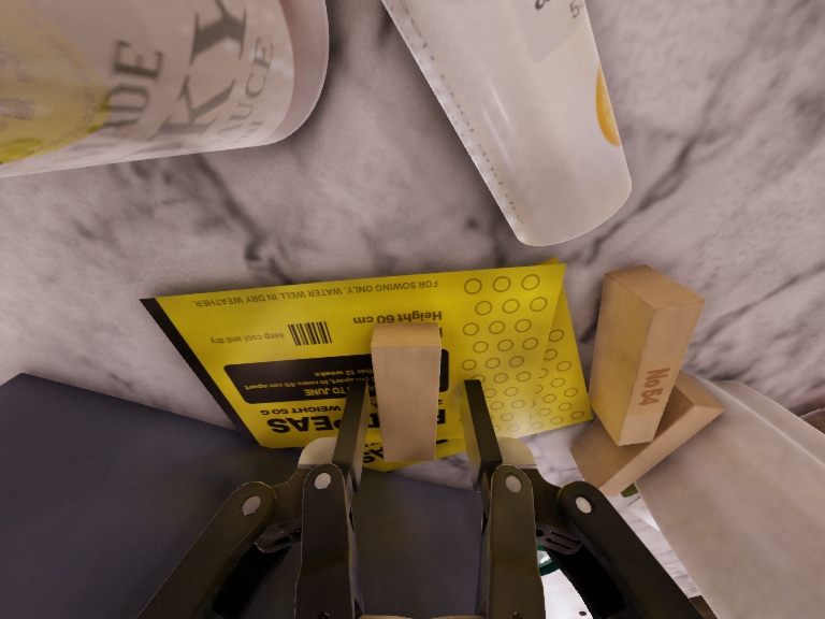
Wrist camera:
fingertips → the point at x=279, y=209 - 9cm
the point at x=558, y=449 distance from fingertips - 11cm
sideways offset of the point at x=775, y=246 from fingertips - 13cm to the right
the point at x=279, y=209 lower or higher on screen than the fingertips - higher
